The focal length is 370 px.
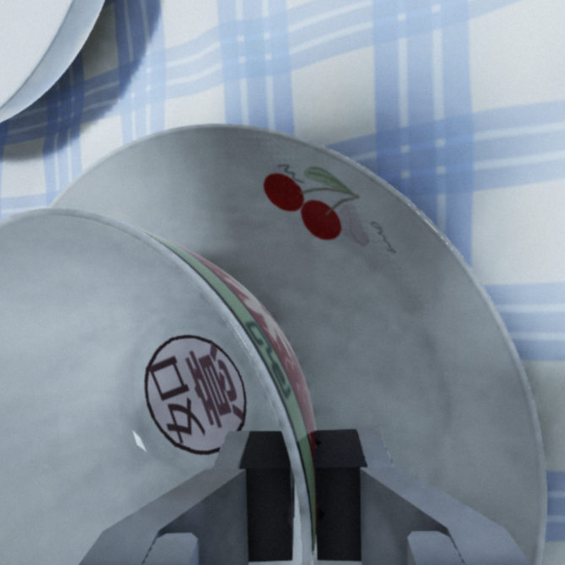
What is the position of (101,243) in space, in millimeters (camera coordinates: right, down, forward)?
(-47, -10, 99)

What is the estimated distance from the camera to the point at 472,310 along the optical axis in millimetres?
89

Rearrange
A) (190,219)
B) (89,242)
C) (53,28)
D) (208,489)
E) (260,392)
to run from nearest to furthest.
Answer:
(208,489) < (89,242) < (260,392) < (190,219) < (53,28)

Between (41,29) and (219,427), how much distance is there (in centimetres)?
19.1

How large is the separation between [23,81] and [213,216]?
8.6 centimetres

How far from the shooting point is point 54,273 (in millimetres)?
111

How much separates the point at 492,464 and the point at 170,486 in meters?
0.101

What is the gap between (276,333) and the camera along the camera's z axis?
83 mm

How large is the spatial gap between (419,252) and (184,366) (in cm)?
8.6

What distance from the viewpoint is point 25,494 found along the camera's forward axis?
12.3 centimetres

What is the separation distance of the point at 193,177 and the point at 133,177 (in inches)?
0.86

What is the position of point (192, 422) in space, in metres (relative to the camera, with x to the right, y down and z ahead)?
(-0.030, 0.047, 0.132)

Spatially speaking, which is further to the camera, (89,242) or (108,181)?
(108,181)

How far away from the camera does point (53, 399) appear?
0.132m

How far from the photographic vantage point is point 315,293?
0.422 ft

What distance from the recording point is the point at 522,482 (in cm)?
8.8

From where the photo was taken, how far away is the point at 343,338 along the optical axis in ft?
0.414

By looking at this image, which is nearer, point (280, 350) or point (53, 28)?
point (280, 350)

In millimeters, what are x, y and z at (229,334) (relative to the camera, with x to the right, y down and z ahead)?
(-17, 16, 121)

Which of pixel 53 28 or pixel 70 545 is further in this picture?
pixel 53 28

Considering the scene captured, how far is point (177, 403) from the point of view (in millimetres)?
134

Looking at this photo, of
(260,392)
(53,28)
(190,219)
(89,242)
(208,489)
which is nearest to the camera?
(208,489)

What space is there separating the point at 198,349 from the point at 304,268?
0.045m
